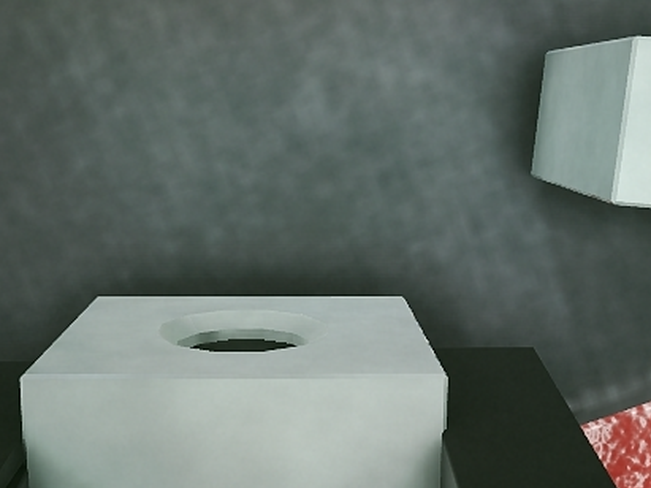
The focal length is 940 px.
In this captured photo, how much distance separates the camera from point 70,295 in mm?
100

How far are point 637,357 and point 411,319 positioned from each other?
3.4 cm

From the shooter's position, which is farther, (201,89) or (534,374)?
(201,89)

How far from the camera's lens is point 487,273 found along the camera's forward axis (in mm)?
101

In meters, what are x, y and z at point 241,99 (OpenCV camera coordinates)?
(-0.009, -0.015, 0.098)

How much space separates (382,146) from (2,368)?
0.044 meters

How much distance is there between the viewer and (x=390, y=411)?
0.066m

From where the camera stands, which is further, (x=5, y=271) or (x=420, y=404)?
(x=5, y=271)

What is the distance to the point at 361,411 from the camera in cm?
6.6

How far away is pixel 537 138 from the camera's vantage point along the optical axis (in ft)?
0.322

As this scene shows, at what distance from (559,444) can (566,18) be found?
50mm

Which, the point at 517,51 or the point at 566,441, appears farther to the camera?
the point at 517,51

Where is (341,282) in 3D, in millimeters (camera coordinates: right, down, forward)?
(2, 4, 101)

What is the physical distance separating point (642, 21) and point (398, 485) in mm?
57

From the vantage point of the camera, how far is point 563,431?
0.220ft

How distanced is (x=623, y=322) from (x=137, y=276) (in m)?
0.053

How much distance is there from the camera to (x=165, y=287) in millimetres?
101

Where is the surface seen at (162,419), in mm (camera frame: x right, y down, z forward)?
(-11, 12, 66)

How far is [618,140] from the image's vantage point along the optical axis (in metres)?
0.074

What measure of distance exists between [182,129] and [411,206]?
25 mm

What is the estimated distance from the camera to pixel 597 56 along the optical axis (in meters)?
0.081
